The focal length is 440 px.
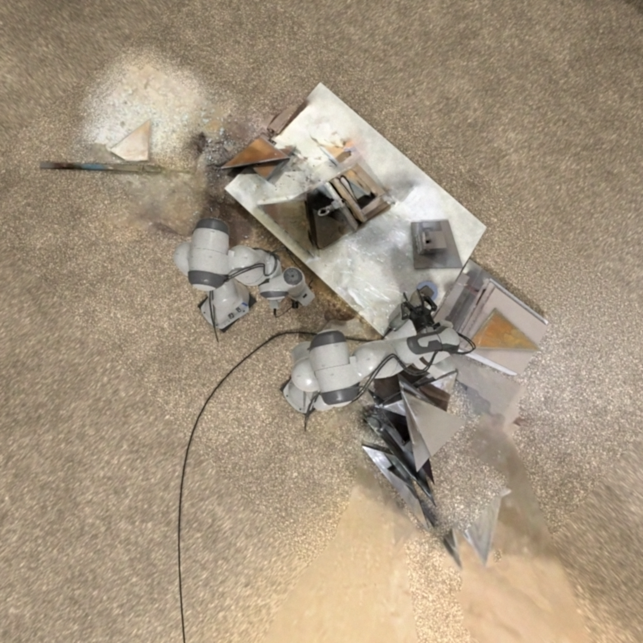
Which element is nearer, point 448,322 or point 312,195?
point 448,322

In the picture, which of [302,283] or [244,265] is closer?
[244,265]

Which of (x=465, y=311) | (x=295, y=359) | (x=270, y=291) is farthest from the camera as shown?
(x=465, y=311)

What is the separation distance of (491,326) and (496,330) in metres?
0.03

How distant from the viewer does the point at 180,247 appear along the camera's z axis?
1.35 metres

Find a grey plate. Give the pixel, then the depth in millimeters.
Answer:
(514, 313), 1830 millimeters

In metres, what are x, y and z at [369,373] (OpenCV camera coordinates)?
(0.133, 0.143, 1.212)

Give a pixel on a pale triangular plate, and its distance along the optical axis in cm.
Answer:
(138, 151), 208.1 cm

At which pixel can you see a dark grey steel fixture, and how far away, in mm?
[438,235], 1927 mm

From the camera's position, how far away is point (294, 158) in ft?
6.64

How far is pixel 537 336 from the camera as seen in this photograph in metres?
1.82

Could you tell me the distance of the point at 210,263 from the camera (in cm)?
126.7

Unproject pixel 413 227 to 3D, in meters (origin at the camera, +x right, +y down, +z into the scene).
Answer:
(0.417, -0.429, 2.003)

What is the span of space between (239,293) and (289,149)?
2.457ft

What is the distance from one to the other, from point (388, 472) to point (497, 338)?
0.71m

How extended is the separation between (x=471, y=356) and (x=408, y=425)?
0.44 metres

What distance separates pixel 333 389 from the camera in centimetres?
120.1

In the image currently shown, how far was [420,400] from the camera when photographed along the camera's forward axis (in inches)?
66.25

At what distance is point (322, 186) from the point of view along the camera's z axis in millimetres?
1941

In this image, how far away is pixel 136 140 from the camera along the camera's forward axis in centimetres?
209.1
